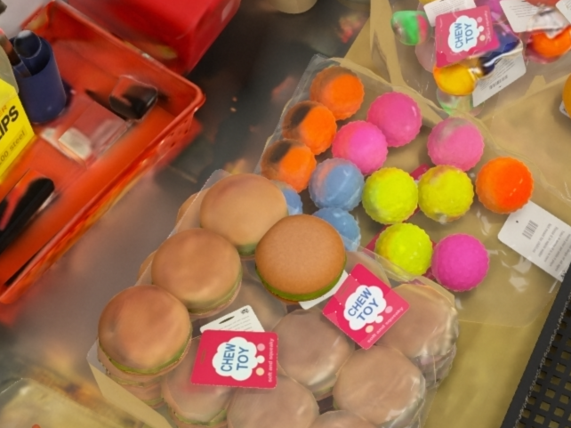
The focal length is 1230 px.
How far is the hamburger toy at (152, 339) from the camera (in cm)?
117.7
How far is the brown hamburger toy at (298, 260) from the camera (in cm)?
121.6
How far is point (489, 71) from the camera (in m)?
1.31
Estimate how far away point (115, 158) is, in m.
1.42
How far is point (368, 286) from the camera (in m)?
1.20
